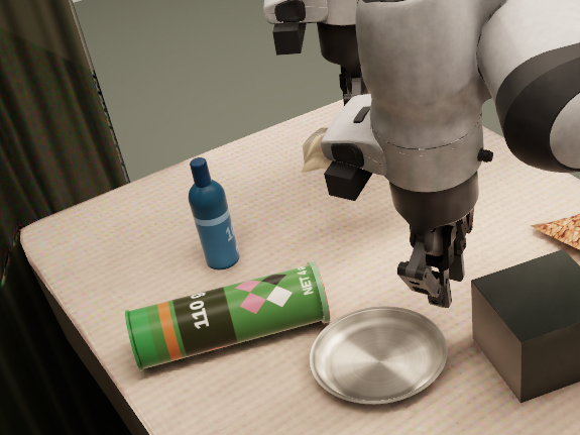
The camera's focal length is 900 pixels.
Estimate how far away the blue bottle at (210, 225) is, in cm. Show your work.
Actual size ≈ 4.2 cm
Edge pixels: (196, 229), (231, 221)
Size in pixels = √((231 − 196)² + (229 − 221)²) = 36 px
Distance from the camera = focal length × actual size / size in pixels = 900 × 4.2 / 36 = 105.0 cm
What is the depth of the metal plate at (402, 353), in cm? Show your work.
Actual size ≈ 14.3 cm
Edge pixels: (309, 354), (447, 354)
Size in pixels = 447 − 309 = 138 px
Distance from the camera = focal length × actual size / size in pixels = 900 × 14.3 / 138 = 93.3 cm
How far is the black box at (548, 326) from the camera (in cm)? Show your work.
Actual size ≈ 13.0 cm
Edge pixels: (525, 262), (570, 385)
Size in pixels = √((570 − 525)² + (385 − 262)²) = 131 px
Distance from the camera = focal length × actual size / size in pixels = 900 × 13.0 / 131 = 89.3 cm
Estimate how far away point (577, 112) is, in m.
0.570
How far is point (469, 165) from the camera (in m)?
0.706
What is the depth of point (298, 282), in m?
0.955
